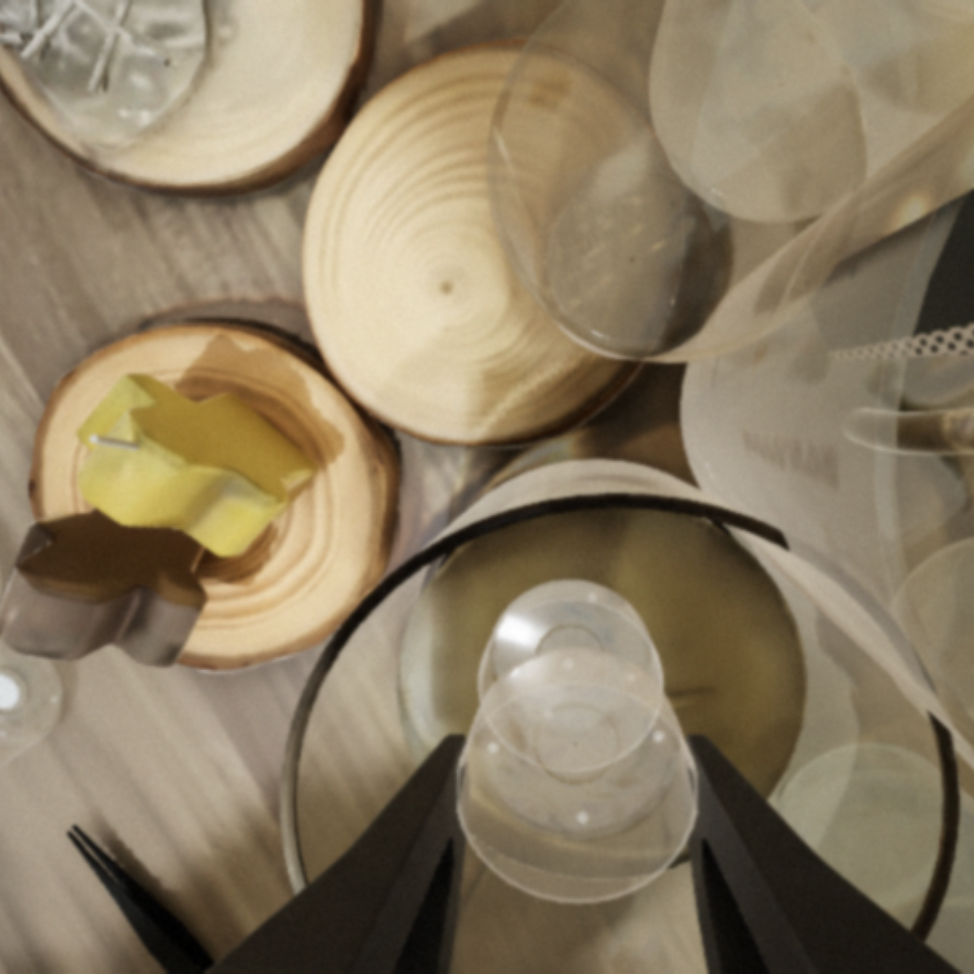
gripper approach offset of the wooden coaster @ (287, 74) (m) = 0.097
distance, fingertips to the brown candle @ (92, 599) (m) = 0.101
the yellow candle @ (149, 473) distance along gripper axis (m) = 0.030
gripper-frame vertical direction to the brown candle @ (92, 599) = up
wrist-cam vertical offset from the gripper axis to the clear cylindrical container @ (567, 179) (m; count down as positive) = -0.094
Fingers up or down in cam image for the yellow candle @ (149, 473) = up
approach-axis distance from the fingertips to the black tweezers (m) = 0.044
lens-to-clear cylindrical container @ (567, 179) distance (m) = 0.149
